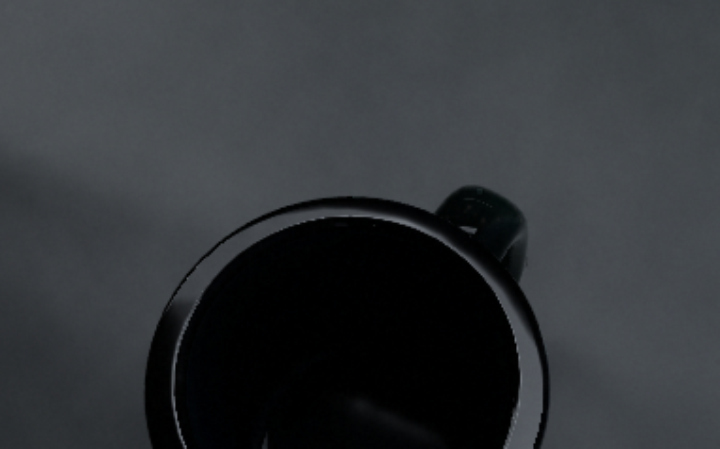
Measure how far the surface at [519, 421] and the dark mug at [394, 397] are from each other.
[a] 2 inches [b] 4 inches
b
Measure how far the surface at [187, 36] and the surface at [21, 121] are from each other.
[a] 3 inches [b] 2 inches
a
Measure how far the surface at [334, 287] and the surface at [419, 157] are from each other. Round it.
4 inches.
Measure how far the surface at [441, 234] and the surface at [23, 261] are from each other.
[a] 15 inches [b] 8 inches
b
